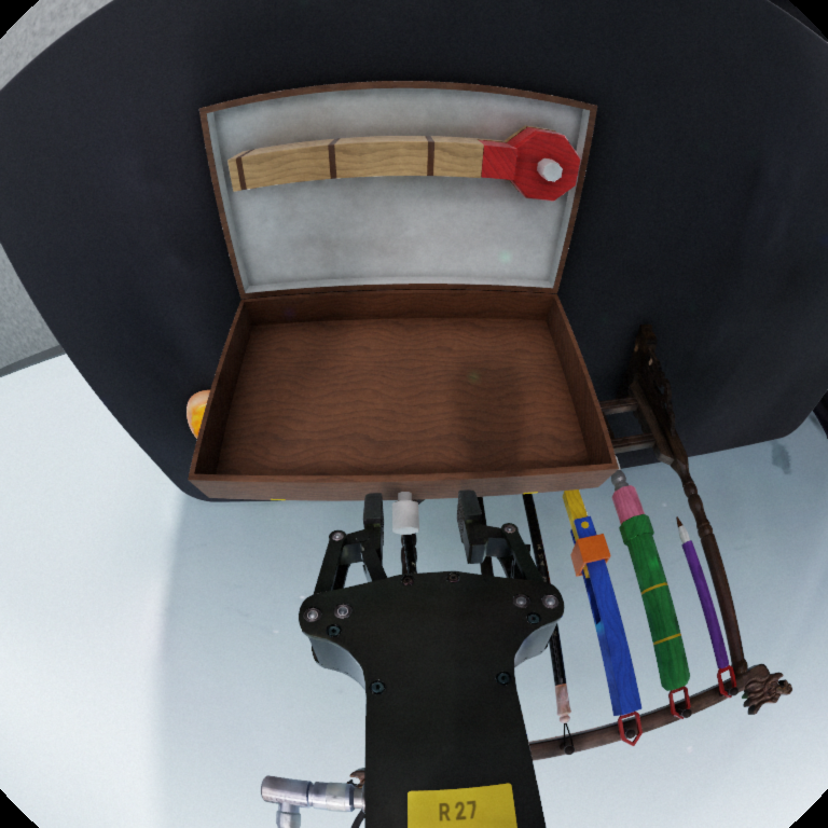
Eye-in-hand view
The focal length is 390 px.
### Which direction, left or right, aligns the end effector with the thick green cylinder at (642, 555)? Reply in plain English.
My answer: right.

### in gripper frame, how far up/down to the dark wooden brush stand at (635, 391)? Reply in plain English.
In the gripper's frame, the vertical correction needed to align with the dark wooden brush stand at (635, 391) is 1.6 cm down.

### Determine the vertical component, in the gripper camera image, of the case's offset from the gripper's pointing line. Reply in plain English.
About 2.6 cm up.

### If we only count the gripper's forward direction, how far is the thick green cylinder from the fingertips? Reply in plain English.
1.7 cm along the approach axis.

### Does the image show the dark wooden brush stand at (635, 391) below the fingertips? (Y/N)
N.

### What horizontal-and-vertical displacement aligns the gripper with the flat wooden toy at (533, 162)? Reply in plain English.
I'd say 7.8 cm to the right and 17.5 cm up.

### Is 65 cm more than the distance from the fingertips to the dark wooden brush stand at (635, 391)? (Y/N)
Y

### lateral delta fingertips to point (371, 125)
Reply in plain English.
Approximately 2.5 cm to the left.

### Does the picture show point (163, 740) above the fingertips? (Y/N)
N.

